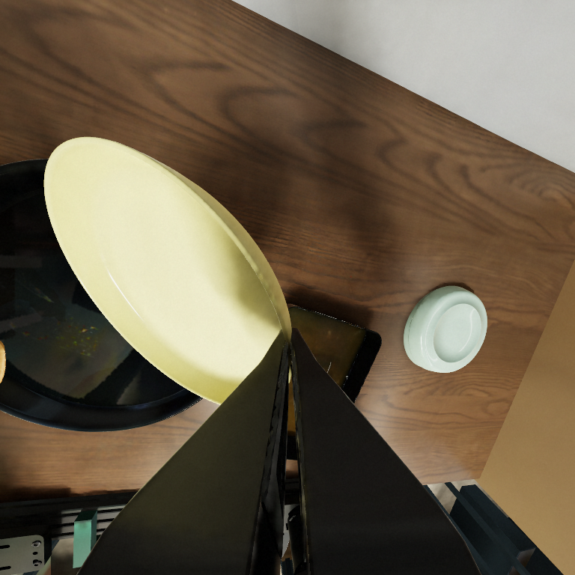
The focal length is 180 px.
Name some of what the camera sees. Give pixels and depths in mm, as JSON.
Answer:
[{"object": "yellow plate", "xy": [165, 280], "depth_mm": 129}]

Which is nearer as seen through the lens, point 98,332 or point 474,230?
point 98,332

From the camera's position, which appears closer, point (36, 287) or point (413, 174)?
point (36, 287)

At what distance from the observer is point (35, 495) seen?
27.9 centimetres

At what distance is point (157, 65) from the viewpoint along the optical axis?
0.21 metres

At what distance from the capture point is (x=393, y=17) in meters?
0.20

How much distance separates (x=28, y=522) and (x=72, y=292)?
0.37m

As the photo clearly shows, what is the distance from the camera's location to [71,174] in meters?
0.09

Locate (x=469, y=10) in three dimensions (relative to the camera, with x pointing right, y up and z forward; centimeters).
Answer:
(19.1, 29.0, 18.4)

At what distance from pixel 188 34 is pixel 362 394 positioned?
61.8 cm

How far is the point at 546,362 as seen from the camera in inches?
16.98

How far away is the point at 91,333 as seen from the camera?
248mm

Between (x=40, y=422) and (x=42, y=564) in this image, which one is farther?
(x=42, y=564)

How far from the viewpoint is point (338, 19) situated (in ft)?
0.69

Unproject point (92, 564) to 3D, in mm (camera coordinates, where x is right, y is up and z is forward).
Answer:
(-23, -33, 21)

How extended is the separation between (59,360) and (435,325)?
0.60 meters

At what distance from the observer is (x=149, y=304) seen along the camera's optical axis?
15.7 centimetres

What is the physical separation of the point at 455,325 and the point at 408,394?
0.18 m
